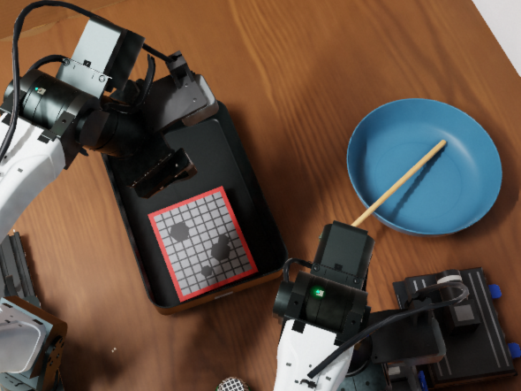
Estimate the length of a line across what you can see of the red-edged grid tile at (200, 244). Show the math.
True size ≈ 10.6 cm
Edges: (164, 259), (240, 229)
Size in the image = √((240 - 164)² + (259 - 229)²) = 82 px
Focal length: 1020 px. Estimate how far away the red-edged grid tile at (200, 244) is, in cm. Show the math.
Depth = focal length · true size / size in the image = 1020 · 10.6 / 82 = 131.9 cm
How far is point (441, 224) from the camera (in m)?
1.34
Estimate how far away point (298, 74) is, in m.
1.48
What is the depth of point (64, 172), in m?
1.41
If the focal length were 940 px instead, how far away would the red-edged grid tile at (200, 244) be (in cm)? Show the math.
Depth = focal length · true size / size in the image = 940 · 10.6 / 82 = 121.5 cm
